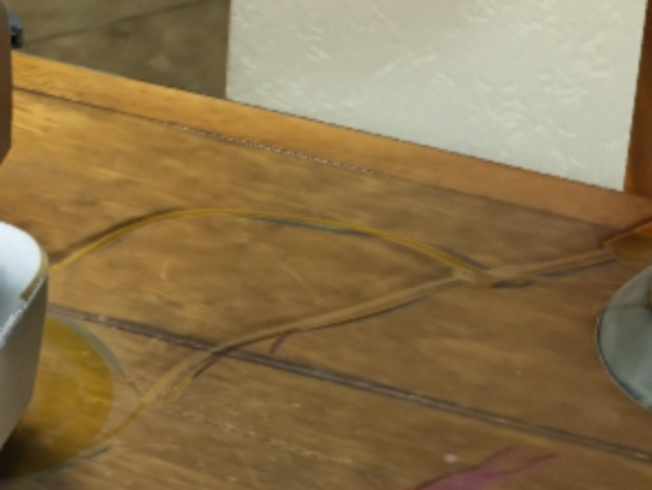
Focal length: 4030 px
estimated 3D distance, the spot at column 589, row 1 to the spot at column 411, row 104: 0.19m.
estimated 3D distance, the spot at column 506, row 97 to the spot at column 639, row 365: 0.90m.
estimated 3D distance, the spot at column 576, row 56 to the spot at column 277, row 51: 0.25m.
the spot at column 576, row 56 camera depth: 3.18m.
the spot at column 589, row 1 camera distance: 3.14m.
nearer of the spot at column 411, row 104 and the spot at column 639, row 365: The spot at column 639, row 365.
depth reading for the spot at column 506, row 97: 3.22m.
